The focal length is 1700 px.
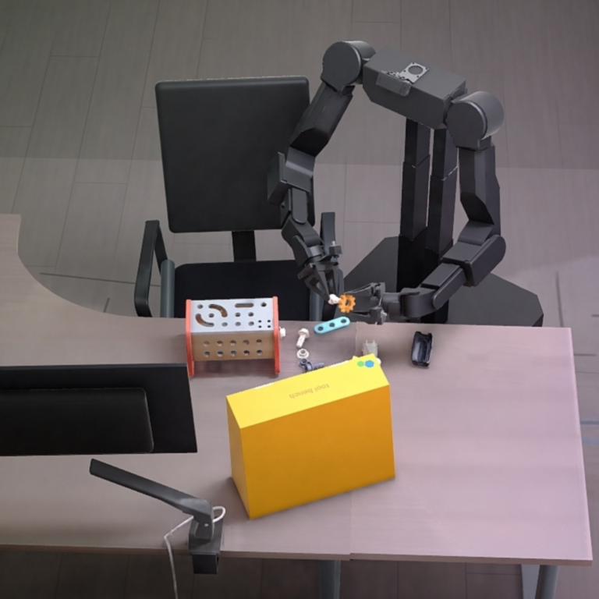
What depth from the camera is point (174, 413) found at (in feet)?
13.00

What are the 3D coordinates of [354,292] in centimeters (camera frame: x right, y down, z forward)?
(14.5, -1.9, 447.2)

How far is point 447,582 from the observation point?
16.201ft

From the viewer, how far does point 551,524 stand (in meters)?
4.19

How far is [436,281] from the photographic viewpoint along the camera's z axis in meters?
4.50

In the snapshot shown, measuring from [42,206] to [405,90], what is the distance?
205.3 centimetres

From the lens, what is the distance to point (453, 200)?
4.98 meters

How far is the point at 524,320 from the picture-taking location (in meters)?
5.34

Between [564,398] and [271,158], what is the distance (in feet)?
3.87

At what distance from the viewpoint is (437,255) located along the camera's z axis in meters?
5.06

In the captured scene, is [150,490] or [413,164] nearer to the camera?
[150,490]

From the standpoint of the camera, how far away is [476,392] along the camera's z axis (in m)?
4.50

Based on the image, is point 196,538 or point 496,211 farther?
point 496,211

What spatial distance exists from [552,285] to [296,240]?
150.7 cm

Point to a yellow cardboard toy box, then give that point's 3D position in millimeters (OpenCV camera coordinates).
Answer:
(349, 419), at (122, 291, 4131)

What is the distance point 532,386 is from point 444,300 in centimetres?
32.9

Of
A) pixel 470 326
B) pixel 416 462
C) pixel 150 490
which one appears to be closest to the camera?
pixel 150 490

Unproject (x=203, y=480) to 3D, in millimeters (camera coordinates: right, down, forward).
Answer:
(-244, 457, 4303)

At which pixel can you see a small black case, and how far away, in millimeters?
(425,342), 4622 millimeters
